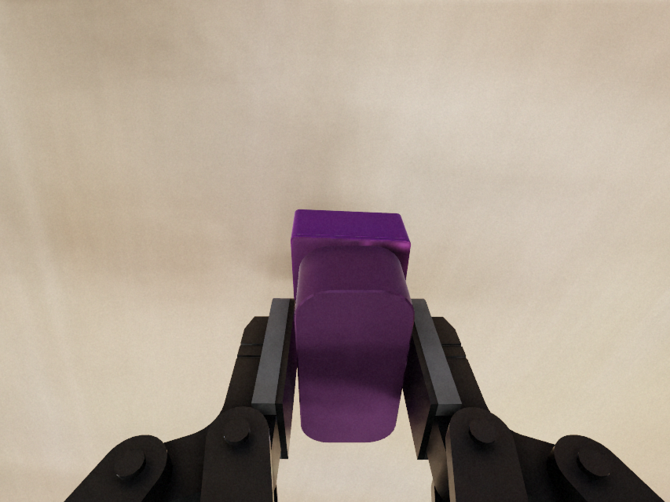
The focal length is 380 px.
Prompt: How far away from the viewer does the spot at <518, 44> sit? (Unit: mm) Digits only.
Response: 122

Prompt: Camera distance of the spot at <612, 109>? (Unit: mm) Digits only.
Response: 133

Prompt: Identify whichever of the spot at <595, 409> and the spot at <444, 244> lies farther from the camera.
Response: spot at <595, 409>

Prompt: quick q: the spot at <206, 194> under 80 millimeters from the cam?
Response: Nope.

